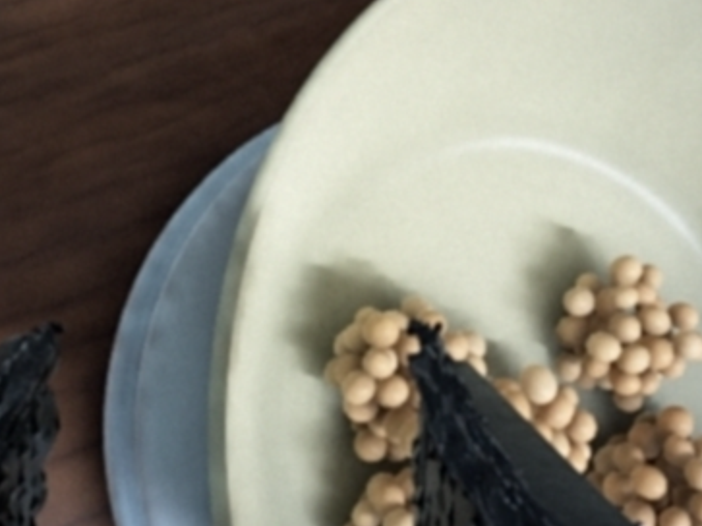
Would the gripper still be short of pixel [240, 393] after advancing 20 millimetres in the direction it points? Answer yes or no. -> yes
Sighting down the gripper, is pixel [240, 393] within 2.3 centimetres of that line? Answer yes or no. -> no
